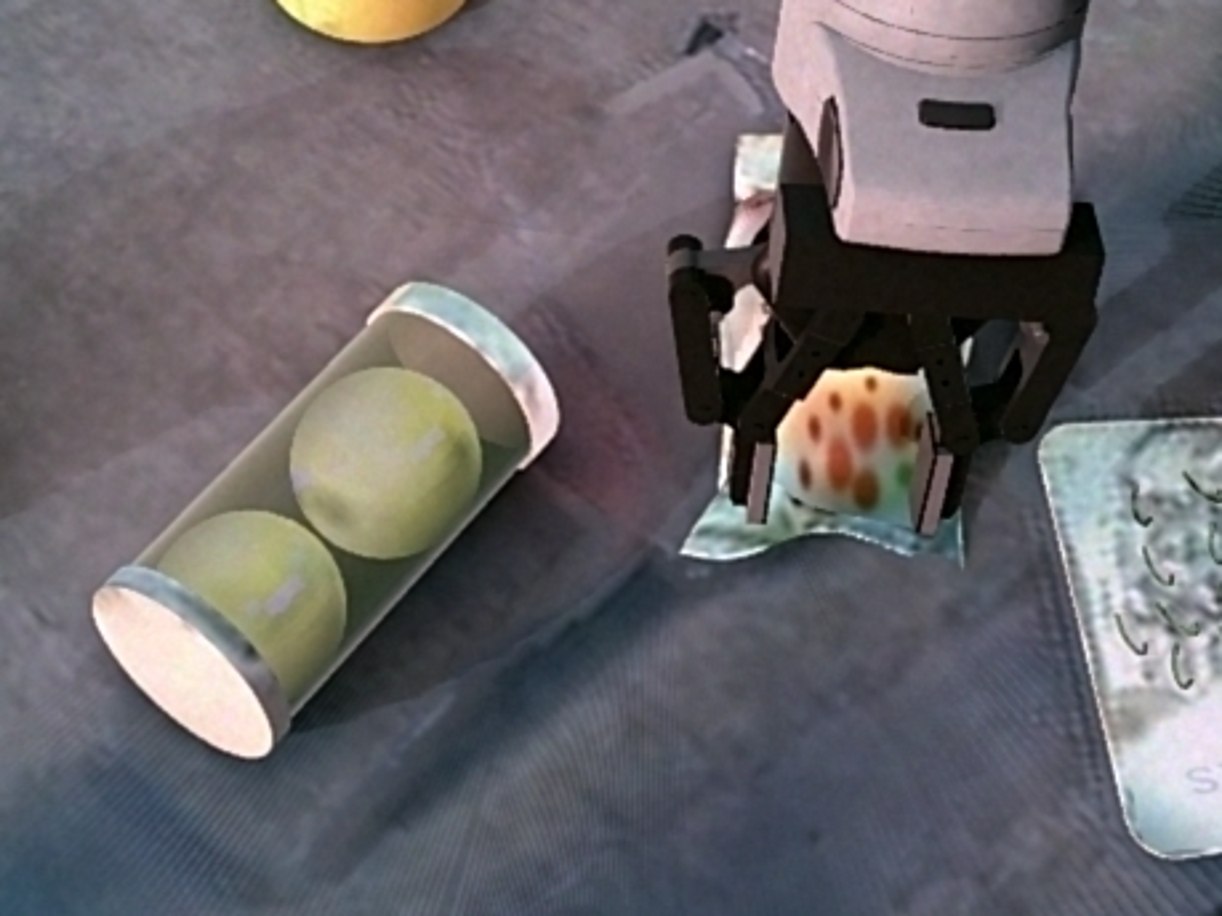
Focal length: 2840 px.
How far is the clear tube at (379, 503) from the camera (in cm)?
94.2
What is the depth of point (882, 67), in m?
0.791
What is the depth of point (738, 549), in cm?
99.4
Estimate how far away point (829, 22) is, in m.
0.801
